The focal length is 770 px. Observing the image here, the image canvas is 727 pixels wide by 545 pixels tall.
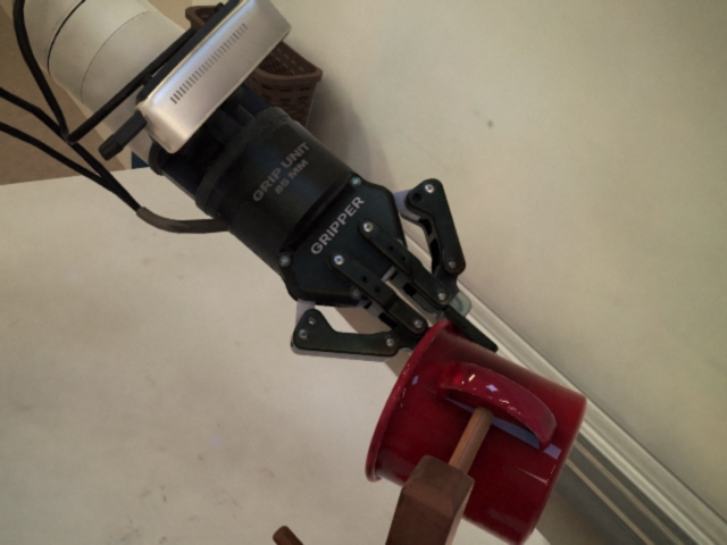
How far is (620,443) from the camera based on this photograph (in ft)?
2.779

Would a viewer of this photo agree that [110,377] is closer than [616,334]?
Yes

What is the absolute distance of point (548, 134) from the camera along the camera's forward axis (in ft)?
2.878

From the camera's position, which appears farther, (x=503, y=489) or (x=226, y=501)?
(x=226, y=501)

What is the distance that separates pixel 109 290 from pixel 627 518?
62.0cm

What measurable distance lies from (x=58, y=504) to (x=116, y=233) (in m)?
0.426

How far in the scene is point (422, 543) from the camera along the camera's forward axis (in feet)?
1.008

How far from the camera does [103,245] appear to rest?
3.132 feet

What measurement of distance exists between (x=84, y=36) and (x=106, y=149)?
0.361 ft

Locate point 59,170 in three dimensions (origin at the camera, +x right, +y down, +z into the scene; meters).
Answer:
(-0.845, -0.283, 2.154)

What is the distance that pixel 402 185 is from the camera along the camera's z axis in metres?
1.127

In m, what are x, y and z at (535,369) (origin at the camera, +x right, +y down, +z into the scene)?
(0.207, 0.117, 0.928)

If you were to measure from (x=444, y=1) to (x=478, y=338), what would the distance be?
2.174 feet

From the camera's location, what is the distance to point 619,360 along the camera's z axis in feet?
2.803

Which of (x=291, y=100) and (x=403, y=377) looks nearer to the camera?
(x=403, y=377)

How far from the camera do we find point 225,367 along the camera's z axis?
2.644 ft

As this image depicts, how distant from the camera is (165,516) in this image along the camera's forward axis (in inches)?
25.33
